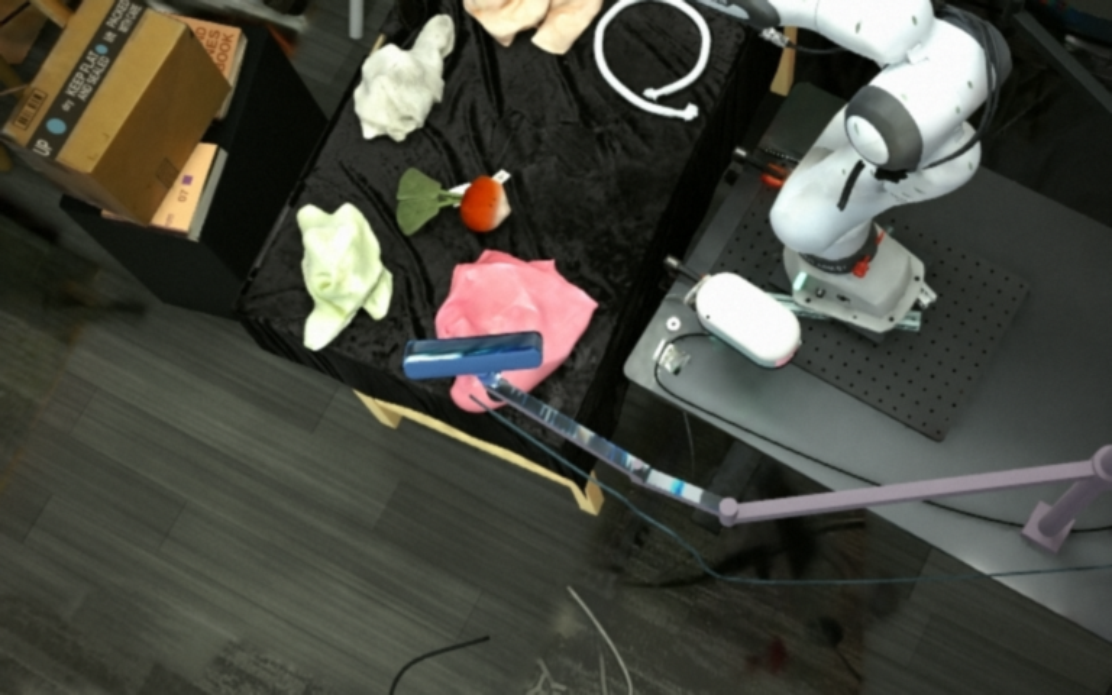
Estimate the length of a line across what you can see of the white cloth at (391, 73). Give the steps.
Actual size ≈ 14.3 cm
Opposite edges: (362, 67), (444, 85)
Size in the image = √((444 − 362)² + (85 − 67)²) = 84 px
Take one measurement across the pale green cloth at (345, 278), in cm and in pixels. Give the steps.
Actual size ≈ 19.2 cm
Opposite edges: (342, 205), (348, 322)
Size in the image = √((348 − 342)² + (322 − 205)²) = 117 px
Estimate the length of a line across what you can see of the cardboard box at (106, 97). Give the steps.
Actual size ≈ 32.2 cm
Opposite edges: (44, 59), (193, 150)
Size in the image = √((193 − 44)² + (150 − 59)²) = 175 px
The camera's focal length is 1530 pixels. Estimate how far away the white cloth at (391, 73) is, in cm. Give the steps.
Distance = focal length × actual size / size in the image = 1530 × 14.3 / 84 = 260.5 cm
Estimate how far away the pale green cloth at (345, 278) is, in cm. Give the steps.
Distance = focal length × actual size / size in the image = 1530 × 19.2 / 117 = 251.1 cm
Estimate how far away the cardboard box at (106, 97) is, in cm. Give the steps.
Distance = focal length × actual size / size in the image = 1530 × 32.2 / 175 = 281.5 cm
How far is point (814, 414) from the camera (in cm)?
243.9
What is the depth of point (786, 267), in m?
2.454
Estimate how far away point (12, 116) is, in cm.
279.1
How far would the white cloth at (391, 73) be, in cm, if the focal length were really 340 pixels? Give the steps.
Distance = focal length × actual size / size in the image = 340 × 14.3 / 84 = 57.9 cm
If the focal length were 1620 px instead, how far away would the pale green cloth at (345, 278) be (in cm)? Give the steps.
Distance = focal length × actual size / size in the image = 1620 × 19.2 / 117 = 265.8 cm
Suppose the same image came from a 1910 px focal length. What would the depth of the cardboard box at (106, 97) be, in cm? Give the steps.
Distance = focal length × actual size / size in the image = 1910 × 32.2 / 175 = 351.4 cm
